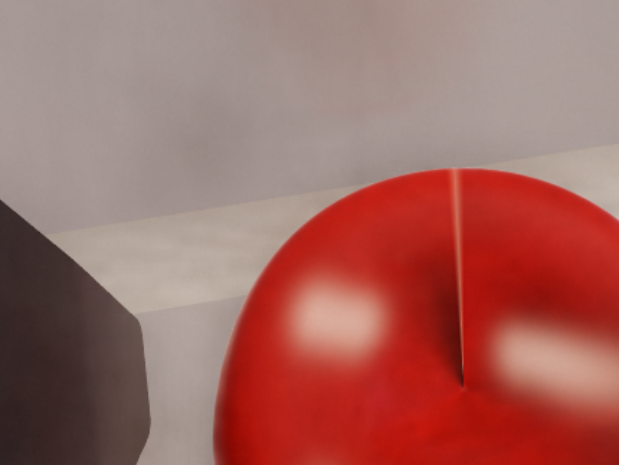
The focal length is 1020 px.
From the lens, the surface at (485,262) is about 9.3 centimeters away.
Along the camera's viewing axis, the surface at (3,408) is 6.9 centimeters out.
From the viewpoint of this photo, the surface at (429,389) is 9.1 centimeters away.
From the viewpoint of this photo, the surface at (599,210) is 9.3 centimeters away.
Along the camera's viewing axis, the surface at (449,298) is 9.3 centimeters out.
